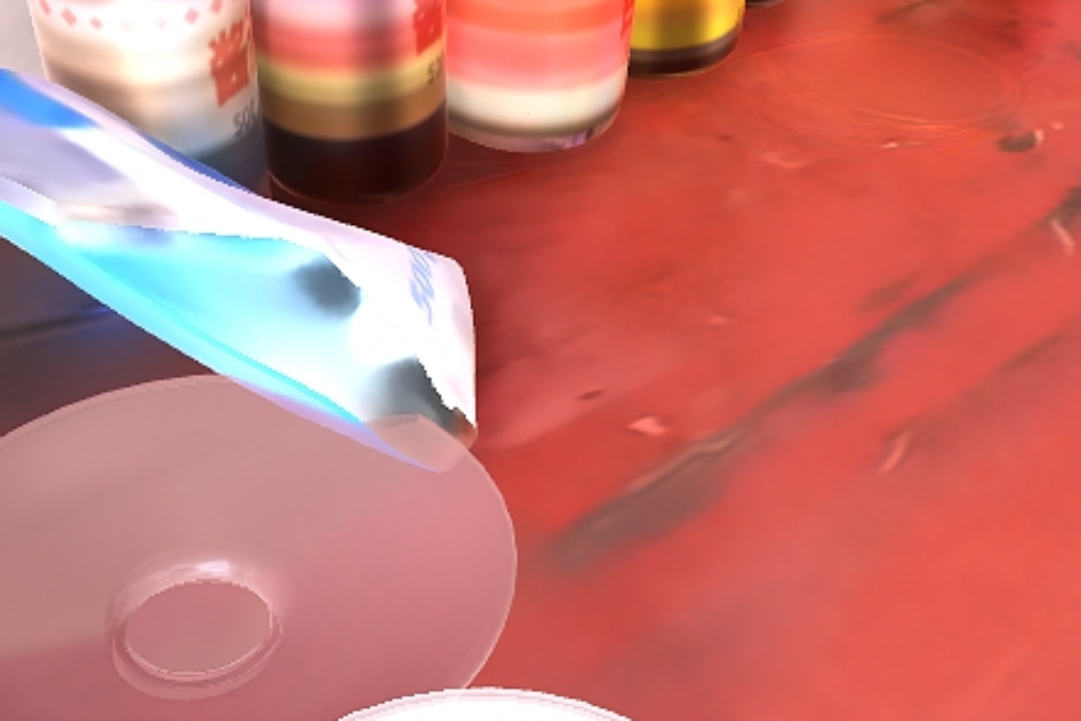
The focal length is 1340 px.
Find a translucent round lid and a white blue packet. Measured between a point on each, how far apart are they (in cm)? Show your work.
Translucent round lid: at (165, 540), depth: about 36.8 cm
White blue packet: at (96, 190), depth: about 33.8 cm
Gap in the image plane: about 8.9 cm
Depth gap = 36.8 - 33.8 = 3.0 cm
Straight-line distance = sqrt(gap in the image plane^2 + depth gap^2) = sqrt(8.9^2 + 3.0^2) = 9.4 cm
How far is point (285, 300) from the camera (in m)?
0.36
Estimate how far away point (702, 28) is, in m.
0.57
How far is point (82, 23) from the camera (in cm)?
38.5
